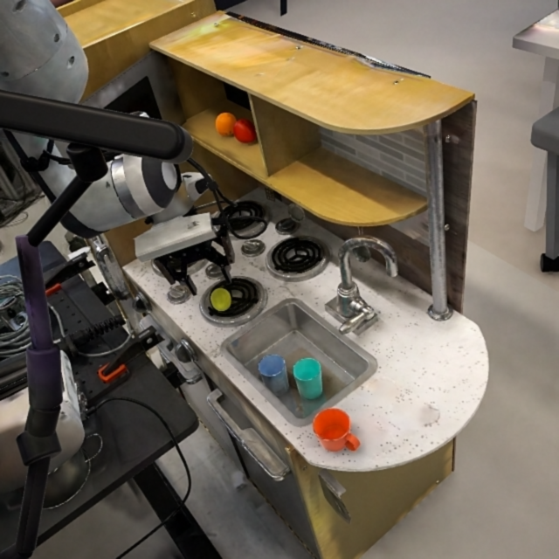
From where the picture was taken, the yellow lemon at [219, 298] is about 1160 millimeters away.
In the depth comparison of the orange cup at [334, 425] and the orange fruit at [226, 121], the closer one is the orange cup.
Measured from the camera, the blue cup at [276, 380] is 1081 millimeters away.
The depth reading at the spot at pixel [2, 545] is 773 millimeters.
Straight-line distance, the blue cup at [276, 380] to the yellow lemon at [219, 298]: 195 millimeters.
